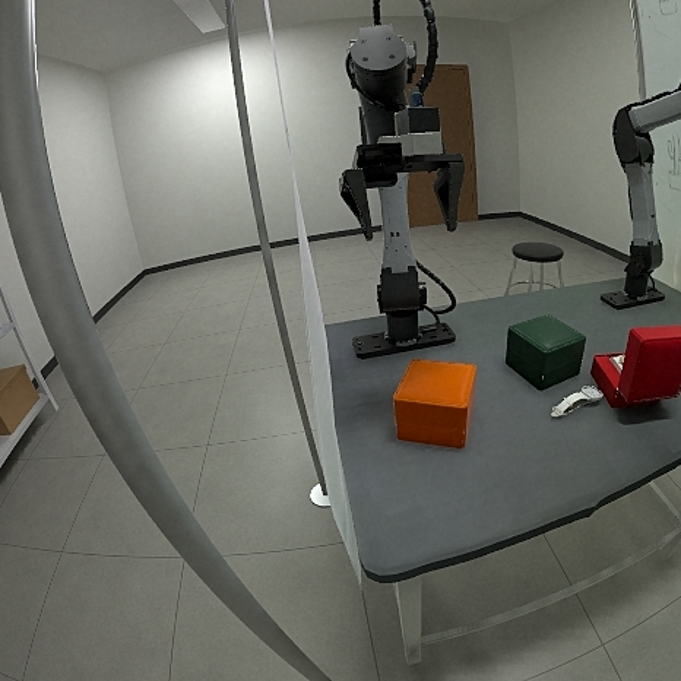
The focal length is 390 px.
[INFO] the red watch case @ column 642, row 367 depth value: 17.1 in
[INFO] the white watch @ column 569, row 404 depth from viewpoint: 20.3 in
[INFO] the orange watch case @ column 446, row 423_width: 4.3 in
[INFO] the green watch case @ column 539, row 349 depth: 22.0 in
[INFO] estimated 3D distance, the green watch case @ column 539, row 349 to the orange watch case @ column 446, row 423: 7.9 in
